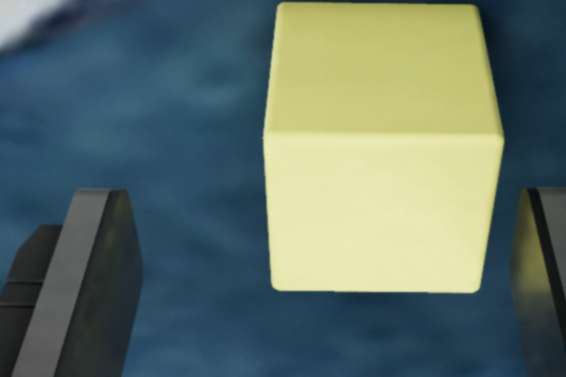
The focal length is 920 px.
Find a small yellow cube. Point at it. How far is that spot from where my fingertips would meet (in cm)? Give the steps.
Where the fingertips would meet: at (325, 236), depth ~ 14.2 cm
Small yellow cube: at (424, 187), depth ~ 13.2 cm
Forward = object depth - fingertip depth = 13.2 - 14.2 = -1.0 cm
Right of the fingertips ~ 1.4 cm
Down from the fingertips ~ -0.8 cm
Distance = sqrt(forward**2 + right**2 + down**2) = sqrt((-1.0)**2 + 1.4**2 + (-0.8)**2) = 1.9 cm
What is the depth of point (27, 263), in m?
0.128
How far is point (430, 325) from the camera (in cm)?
20.7
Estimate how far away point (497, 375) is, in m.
0.219
